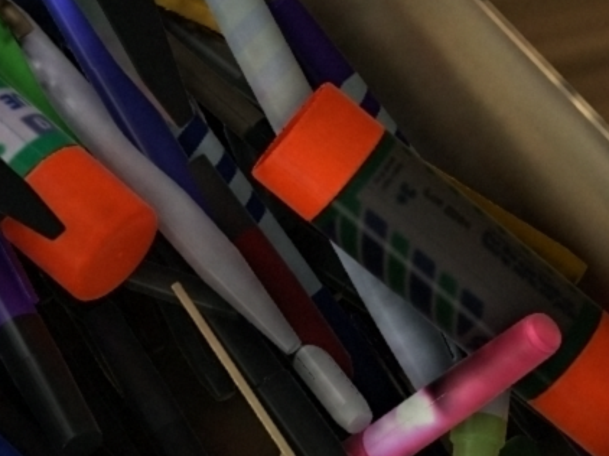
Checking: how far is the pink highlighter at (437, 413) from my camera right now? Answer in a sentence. The depth is 60.6 cm.
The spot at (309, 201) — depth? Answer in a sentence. Its depth is about 60.4 cm.
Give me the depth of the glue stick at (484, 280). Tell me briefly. Estimated at 60.3 cm.
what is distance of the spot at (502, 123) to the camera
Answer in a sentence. Its depth is about 61.6 cm.
